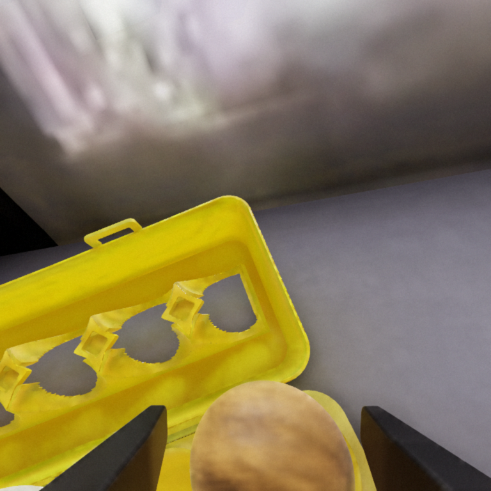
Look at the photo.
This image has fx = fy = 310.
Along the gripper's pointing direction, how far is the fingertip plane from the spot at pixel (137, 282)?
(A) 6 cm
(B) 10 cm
B
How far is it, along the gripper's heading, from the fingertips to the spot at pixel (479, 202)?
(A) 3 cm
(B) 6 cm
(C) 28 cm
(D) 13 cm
D
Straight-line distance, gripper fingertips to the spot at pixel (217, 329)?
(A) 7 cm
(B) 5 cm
A
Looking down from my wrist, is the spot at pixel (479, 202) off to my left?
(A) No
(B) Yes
A
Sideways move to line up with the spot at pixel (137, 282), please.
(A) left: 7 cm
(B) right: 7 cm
A
